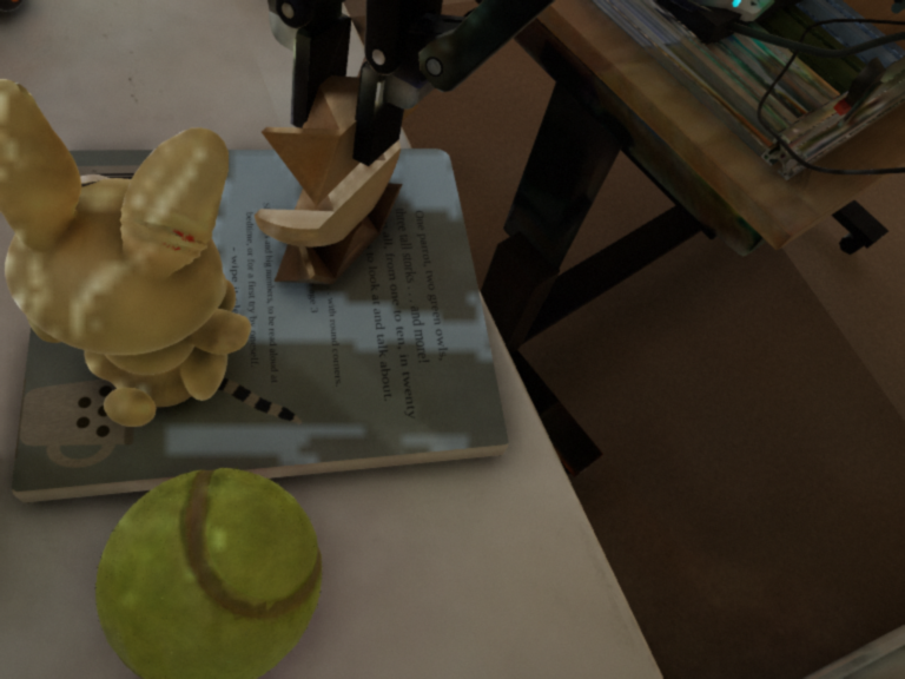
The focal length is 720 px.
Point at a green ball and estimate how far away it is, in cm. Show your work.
Location: (252, 567)
Edge pixels: (96, 572), (321, 572)
Apparent span = 321 - 96 = 225 px
Actual span: about 6.0 cm
Depth = focal length * actual span / apparent span = 720 * 6.0 / 225 = 19.2 cm
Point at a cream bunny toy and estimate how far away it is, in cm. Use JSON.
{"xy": [91, 277], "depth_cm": 19.6}
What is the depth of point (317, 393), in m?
0.285
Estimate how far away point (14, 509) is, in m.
0.261
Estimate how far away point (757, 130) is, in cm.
76.1
